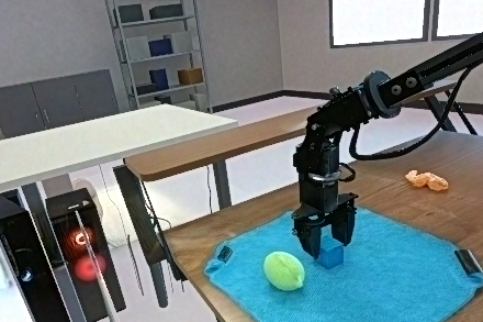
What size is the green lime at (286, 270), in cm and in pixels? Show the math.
Actual size ~ 4.7 cm
Endpoints: (264, 270), (304, 270)
Size in pixels = 304 - 264 = 40 px
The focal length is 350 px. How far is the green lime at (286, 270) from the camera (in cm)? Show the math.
Depth = focal length * actual size / size in pixels = 350 * 4.7 / 40 = 41.1 cm
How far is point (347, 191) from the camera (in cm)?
67.1
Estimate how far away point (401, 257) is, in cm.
46.4
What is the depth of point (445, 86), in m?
0.826
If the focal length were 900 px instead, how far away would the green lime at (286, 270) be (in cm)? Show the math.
Depth = focal length * actual size / size in pixels = 900 * 4.7 / 40 = 105.8 cm
